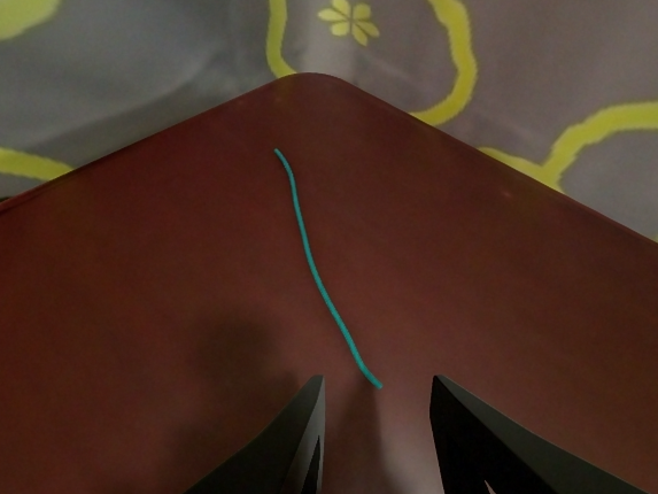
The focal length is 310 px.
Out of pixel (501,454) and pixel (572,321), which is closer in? Pixel (501,454)
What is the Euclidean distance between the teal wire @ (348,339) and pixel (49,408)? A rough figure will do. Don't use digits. Thirteen centimetres
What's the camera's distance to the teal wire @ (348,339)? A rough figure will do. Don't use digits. Fourteen centimetres
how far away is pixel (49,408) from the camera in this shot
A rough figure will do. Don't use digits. Thirteen centimetres
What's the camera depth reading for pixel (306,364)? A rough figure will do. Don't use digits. Fourteen centimetres
